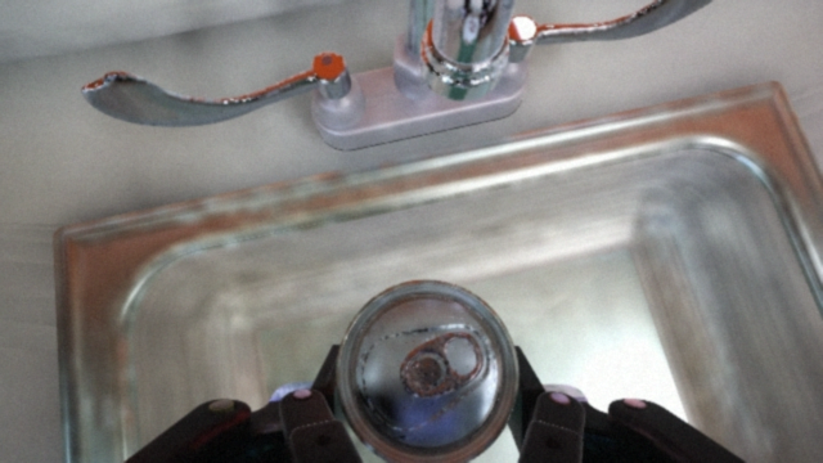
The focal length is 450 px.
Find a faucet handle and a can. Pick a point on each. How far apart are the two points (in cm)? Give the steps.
Faucet handle: pixel (531, 32), depth ≈ 23.2 cm
Can: pixel (436, 344), depth ≈ 13.2 cm
Gap in the image plane ≈ 14.8 cm
Depth gap = 23.2 − 13.2 = 10.0 cm
Distance = √(gap in the image plane² + depth gap²) = √(14.8² + 10.0²) = 17.9 cm
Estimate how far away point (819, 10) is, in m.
0.317
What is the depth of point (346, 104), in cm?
25.3
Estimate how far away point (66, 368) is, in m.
0.254
